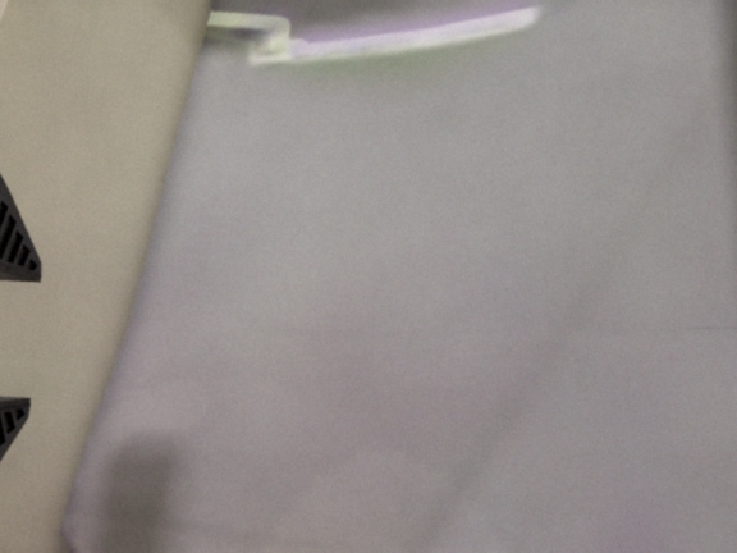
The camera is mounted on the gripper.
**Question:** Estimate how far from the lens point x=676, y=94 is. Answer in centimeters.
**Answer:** 33.4 centimetres

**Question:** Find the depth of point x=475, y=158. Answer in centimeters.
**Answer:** 35.0 centimetres

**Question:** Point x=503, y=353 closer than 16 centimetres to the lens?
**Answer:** no

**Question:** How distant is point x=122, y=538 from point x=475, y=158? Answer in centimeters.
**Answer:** 18.5 centimetres

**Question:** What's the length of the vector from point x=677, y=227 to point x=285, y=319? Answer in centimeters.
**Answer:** 14.1 centimetres

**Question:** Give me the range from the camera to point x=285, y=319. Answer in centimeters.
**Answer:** 34.2 centimetres

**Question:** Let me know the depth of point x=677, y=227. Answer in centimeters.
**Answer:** 30.8 centimetres

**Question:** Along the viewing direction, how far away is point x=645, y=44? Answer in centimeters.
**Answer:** 34.8 centimetres

